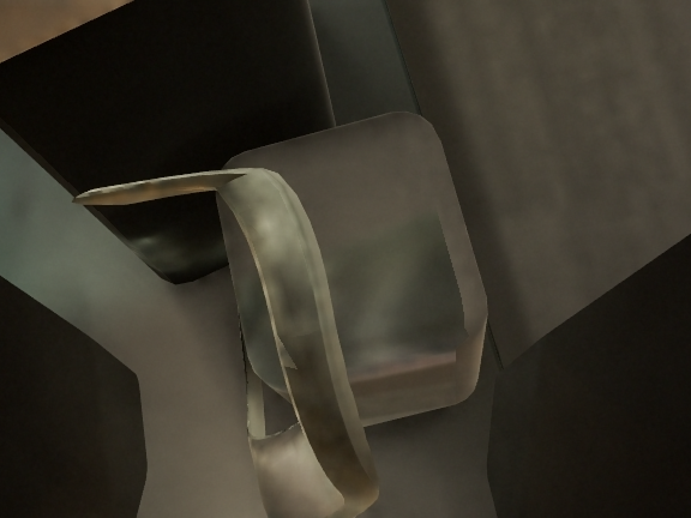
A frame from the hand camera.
How far do you reckon the small grey block near (x=384, y=217) is from the point at (x=92, y=142) (cm)? -> That's roughly 4.2 centimeters.
How far do you reckon the point at (x=85, y=108) is from the point at (x=456, y=48) (cm)? -> That's roughly 95.9 centimeters.
How far do you reckon the point at (x=474, y=314) is from the point at (x=533, y=381) (cm)? -> That's roughly 5.1 centimeters.
How far do you reckon the point at (x=72, y=127) is from the point at (x=318, y=451) (cm)? -> That's roughly 6.8 centimeters.
